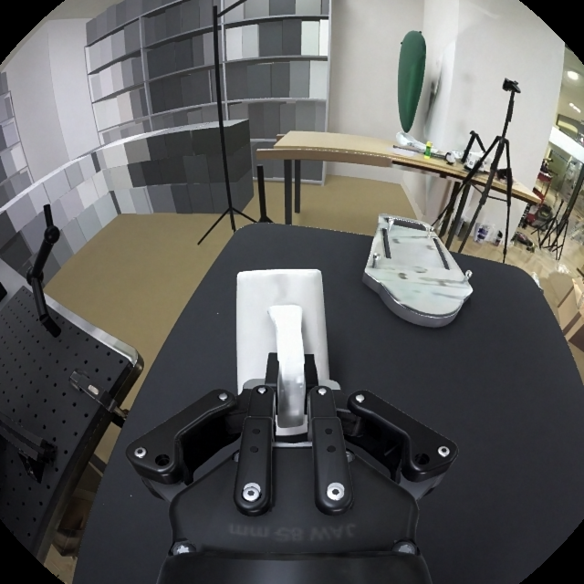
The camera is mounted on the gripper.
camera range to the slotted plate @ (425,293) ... 33.4cm
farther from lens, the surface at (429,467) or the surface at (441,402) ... The surface at (441,402)
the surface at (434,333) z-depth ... 31.0cm
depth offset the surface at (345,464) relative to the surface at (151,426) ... -14.9cm
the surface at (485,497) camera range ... 14.9cm
